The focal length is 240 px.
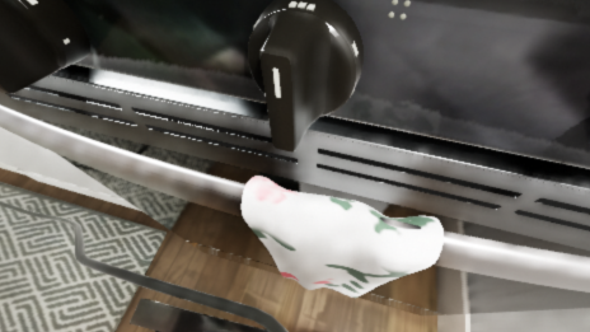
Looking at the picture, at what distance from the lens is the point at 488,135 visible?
0.392ft

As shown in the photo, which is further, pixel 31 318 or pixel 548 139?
pixel 31 318

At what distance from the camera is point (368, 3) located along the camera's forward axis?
0.305ft

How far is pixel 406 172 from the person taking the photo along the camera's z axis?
169 millimetres

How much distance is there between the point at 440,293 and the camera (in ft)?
1.367

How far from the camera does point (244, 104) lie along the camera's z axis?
7.00 inches

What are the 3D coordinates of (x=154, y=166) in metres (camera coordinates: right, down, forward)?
(-0.086, 0.001, 0.156)

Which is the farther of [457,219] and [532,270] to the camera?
[457,219]

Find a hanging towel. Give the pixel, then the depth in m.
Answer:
(336, 228), 0.130 m

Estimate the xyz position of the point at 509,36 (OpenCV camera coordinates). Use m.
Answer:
(0.079, -0.047, 0.085)

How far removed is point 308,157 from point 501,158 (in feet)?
0.419

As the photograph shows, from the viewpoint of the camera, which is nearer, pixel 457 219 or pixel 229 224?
pixel 457 219

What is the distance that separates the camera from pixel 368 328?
72.9cm

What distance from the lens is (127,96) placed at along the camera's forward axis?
195mm

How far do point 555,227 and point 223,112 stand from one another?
0.259 m

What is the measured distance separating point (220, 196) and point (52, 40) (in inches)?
4.55

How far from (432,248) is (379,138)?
0.240 ft

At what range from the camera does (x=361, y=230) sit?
0.421 feet
